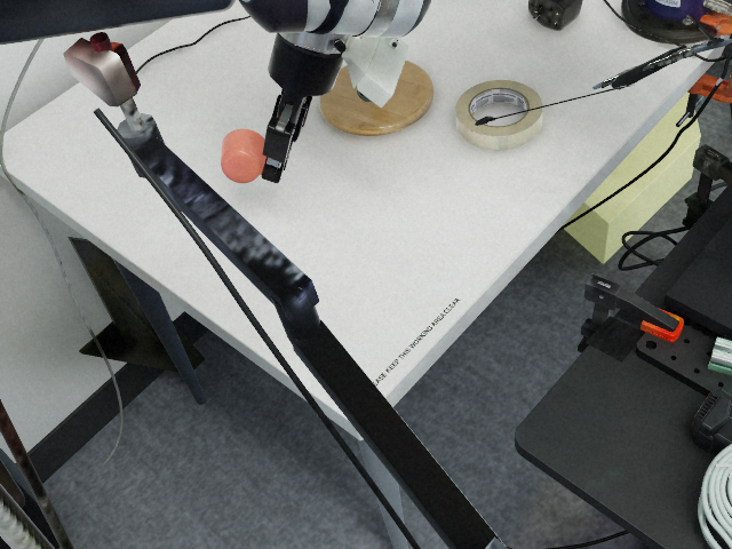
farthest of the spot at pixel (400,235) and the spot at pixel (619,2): the spot at pixel (619,2)
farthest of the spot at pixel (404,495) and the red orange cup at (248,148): the spot at pixel (404,495)
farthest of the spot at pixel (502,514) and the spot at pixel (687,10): the spot at pixel (502,514)
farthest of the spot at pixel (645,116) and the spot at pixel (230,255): the spot at pixel (645,116)
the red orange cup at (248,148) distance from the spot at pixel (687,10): 676 mm
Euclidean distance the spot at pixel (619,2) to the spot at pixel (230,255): 1030 mm
